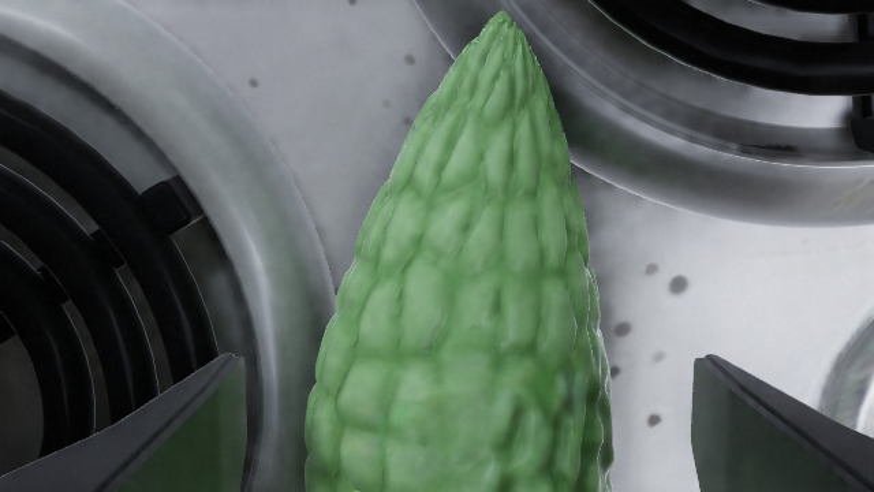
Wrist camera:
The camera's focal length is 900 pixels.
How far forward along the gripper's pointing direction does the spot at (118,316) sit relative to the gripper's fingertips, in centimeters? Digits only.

1.4

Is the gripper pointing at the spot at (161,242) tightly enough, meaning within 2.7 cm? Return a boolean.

False

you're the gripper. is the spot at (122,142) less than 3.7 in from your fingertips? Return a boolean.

True

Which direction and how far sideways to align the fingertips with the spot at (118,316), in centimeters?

left by 4.9

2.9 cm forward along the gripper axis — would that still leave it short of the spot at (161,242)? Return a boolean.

False

